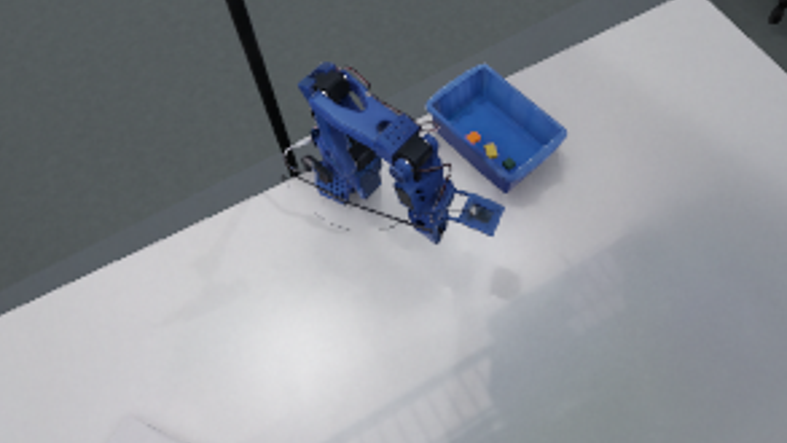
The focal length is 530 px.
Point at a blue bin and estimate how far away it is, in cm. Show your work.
Position in the image: (508, 108)
Edge pixels: (461, 155), (523, 94)
Span in pixels = sqrt((523 - 461)^2 + (155 - 94)^2) = 87 px
Actual span ≈ 14.2 cm
Distance = focal length * actual span / span in pixels = 530 * 14.2 / 87 = 86.5 cm
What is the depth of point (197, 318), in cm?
78.5
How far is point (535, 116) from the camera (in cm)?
85.7
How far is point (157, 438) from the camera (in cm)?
71.3
